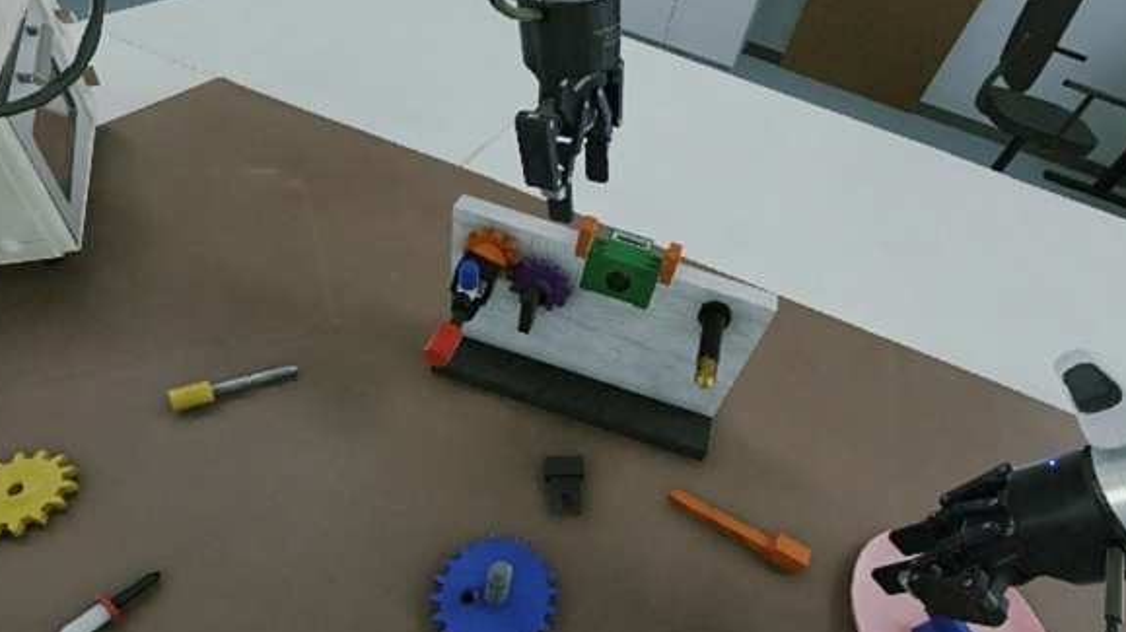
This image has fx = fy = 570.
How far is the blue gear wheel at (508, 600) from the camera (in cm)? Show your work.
Real span: about 10.1 cm
Opposite edges: (429, 600), (552, 600)
Span in the image = 552 - 429 = 123 px
Depth = focal length * real span / span in the image = 570 * 10.1 / 123 = 46.8 cm
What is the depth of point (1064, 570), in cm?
33.7
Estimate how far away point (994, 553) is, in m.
0.364
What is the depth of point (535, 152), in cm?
42.2
